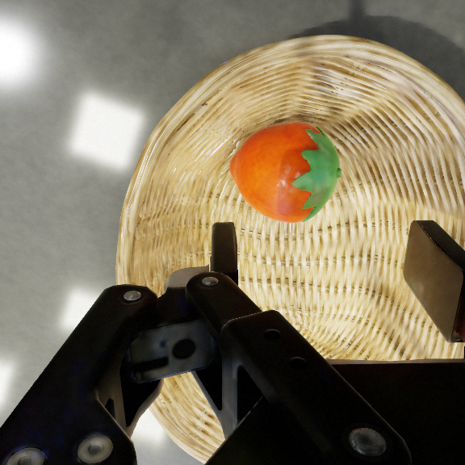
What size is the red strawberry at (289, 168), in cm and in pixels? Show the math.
Actual size: about 4.4 cm
Endpoints: (251, 206), (325, 133)
Apparent size = sqrt((325 - 251)^2 + (206 - 133)^2) = 104 px
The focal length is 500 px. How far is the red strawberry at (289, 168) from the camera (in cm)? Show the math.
Depth = focal length * actual size / apparent size = 500 * 4.4 / 104 = 21.2 cm
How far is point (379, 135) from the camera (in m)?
0.222
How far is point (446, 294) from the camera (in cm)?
13.4
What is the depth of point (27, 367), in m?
0.311
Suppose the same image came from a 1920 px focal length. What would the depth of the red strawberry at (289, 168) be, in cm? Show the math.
Depth = focal length * actual size / apparent size = 1920 * 4.4 / 104 = 81.2 cm
